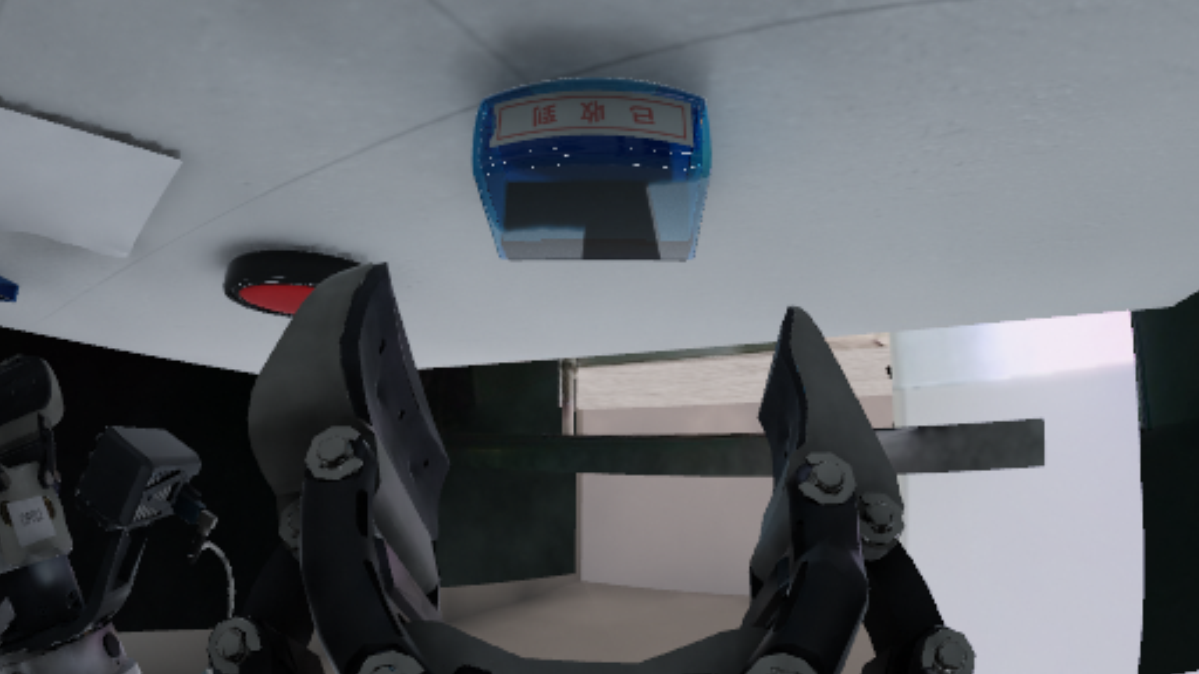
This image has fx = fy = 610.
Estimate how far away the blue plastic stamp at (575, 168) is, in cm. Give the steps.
True span ≈ 4.4 cm
Opposite edges: (473, 167), (711, 170)
Span in the image = √((711 - 473)² + (170 - 167)²) = 238 px
Distance = focal length × true span / span in the image = 610 × 4.4 / 238 = 11.3 cm
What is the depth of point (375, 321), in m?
0.093
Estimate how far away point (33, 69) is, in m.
0.078
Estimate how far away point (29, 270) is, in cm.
20.4
